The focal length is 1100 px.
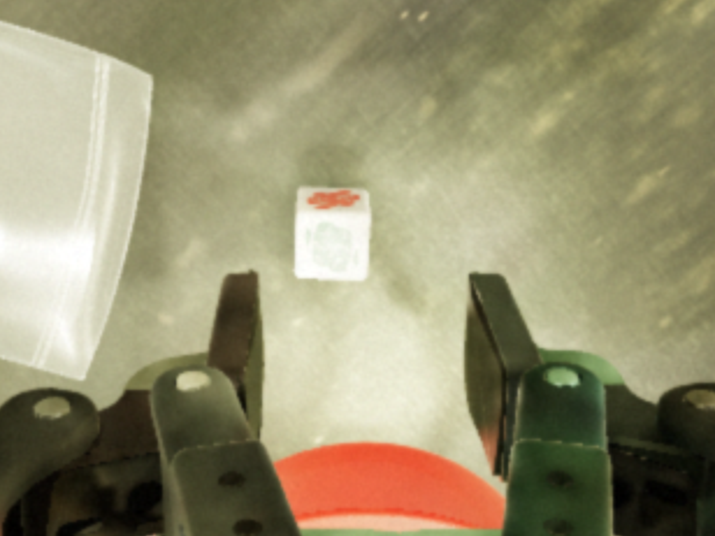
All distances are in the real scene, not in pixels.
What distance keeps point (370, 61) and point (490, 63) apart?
0.026 meters

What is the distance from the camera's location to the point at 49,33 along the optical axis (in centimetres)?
23.2

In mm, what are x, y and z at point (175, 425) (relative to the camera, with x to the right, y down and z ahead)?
(-24, 21, 146)

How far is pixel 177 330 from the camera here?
0.866ft

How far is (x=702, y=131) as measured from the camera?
248mm

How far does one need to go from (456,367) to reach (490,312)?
3.51 inches

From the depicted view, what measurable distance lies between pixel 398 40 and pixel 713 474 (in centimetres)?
12.1

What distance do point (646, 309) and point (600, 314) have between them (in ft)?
0.036

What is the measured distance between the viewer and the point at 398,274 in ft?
0.854

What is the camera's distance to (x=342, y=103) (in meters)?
0.242

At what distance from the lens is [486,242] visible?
0.258 metres

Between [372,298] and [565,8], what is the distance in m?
0.079

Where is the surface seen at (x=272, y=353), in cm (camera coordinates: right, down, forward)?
(-2.1, 2.1, 26.8)

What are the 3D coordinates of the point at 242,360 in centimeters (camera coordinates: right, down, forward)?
(-1.7, 1.4, 16.6)

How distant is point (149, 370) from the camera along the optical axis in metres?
0.171

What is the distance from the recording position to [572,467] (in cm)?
13.3

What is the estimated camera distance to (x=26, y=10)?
0.755 feet
